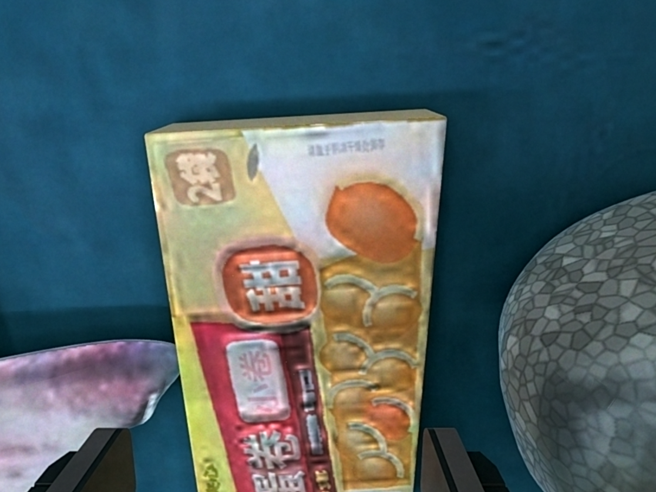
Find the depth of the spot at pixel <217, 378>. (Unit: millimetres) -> 142 mm
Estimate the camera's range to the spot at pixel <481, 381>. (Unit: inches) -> 6.8 in
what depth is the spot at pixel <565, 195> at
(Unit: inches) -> 5.9 in
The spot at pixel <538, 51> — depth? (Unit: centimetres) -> 13.5 cm
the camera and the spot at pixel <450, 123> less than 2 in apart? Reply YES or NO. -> NO
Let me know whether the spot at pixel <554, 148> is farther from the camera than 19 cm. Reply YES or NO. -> NO
